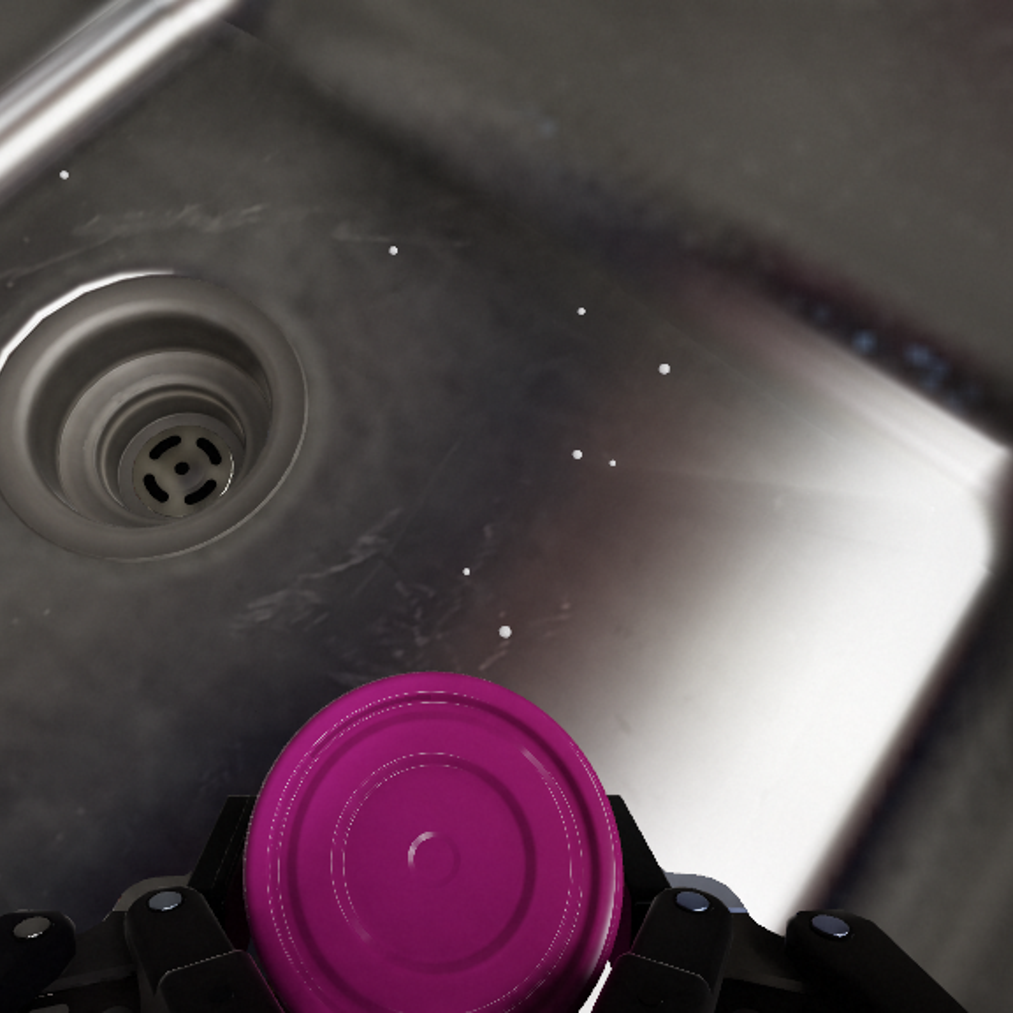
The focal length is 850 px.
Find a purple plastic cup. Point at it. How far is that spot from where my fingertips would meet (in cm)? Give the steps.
Where the fingertips would meet: pixel (423, 824), depth ≈ 18.2 cm
Purple plastic cup: pixel (414, 838), depth ≈ 12.9 cm
Ahead = object depth - fingertip depth = 12.9 - 18.2 = -5.3 cm
Right of the fingertips ≈ -0.2 cm
Down from the fingertips ≈ -1.8 cm
Distance = sqrt(ahead^2 + right^2 + down^2) = sqrt((-5.3)^2 + (-0.2)^2 + (-1.8)^2) = 5.6 cm
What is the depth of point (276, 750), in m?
0.25
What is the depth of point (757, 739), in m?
0.25
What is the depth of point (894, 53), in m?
0.23
